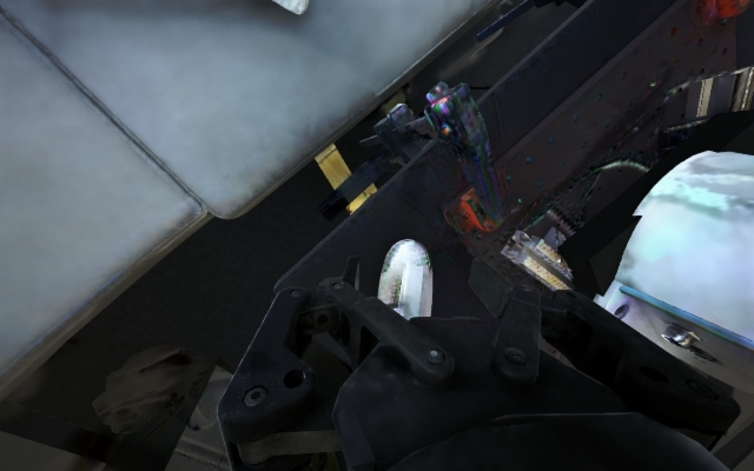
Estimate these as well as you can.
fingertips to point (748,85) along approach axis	4.7 centimetres.
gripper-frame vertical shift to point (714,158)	7.3 centimetres up.
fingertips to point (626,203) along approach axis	2.2 centimetres.
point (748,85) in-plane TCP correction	27.0 centimetres right, 12.7 centimetres up.
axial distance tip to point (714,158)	1.0 centimetres.
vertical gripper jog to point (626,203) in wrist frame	3.9 centimetres up.
